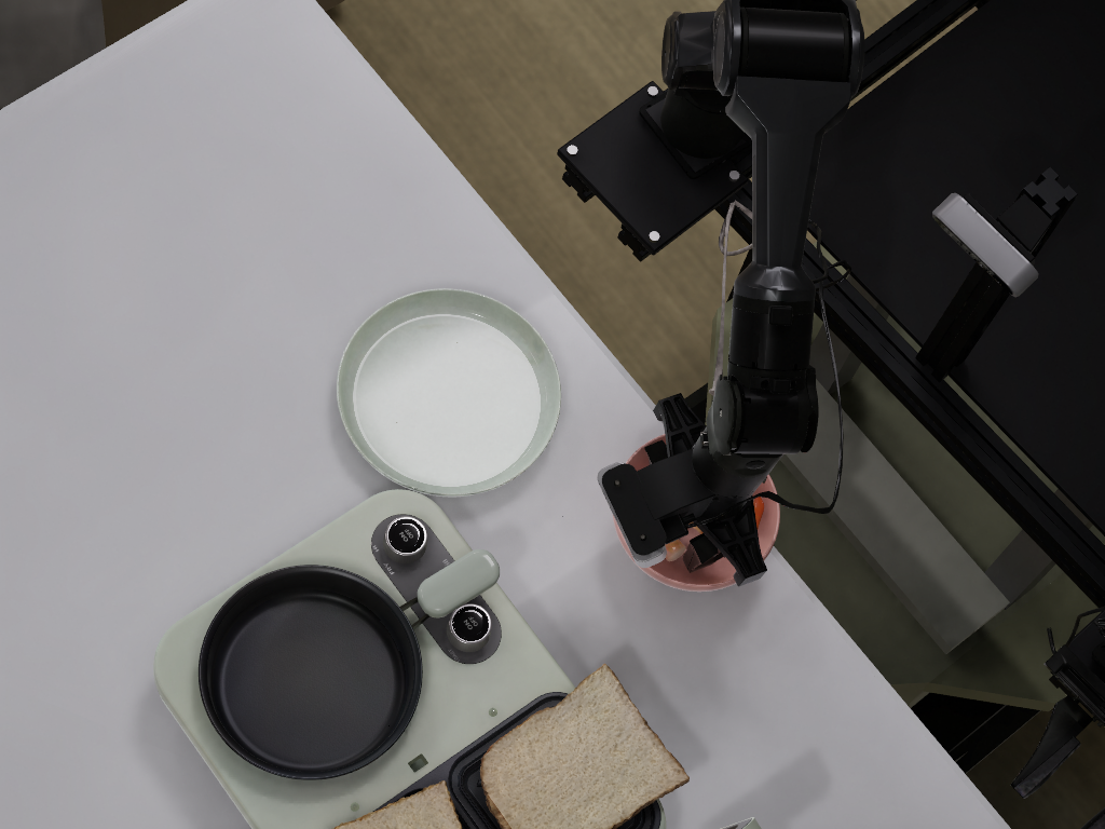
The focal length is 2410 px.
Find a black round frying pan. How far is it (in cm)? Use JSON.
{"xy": [333, 640], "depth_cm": 180.9}
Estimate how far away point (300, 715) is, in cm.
178.3
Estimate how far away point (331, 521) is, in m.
1.84
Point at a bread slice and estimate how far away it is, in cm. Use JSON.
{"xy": [597, 766], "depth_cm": 176.8}
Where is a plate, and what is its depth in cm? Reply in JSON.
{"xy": [444, 371], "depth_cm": 195.2}
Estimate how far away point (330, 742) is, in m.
1.78
